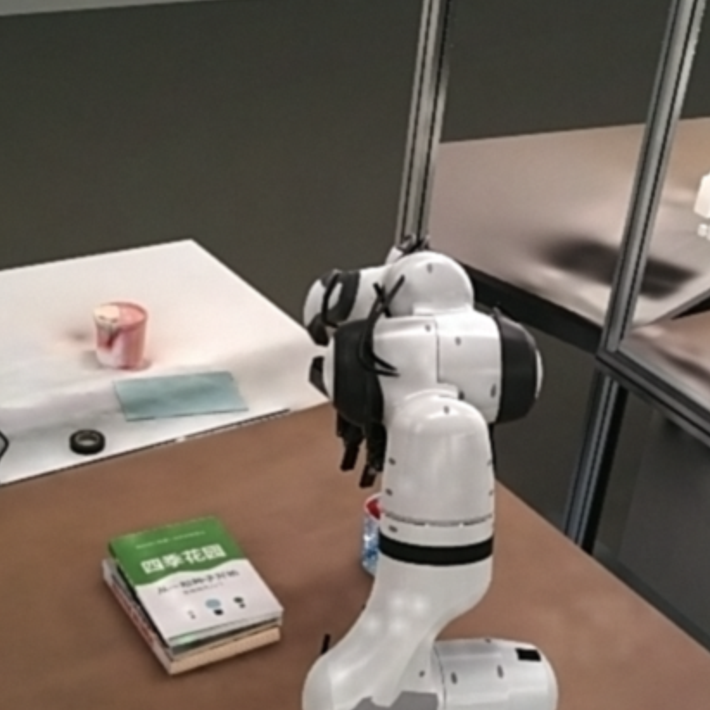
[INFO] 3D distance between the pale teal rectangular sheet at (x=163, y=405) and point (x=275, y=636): 0.66 meters
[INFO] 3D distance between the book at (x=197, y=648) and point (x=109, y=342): 0.84 meters
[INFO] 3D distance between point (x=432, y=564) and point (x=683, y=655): 0.84 meters
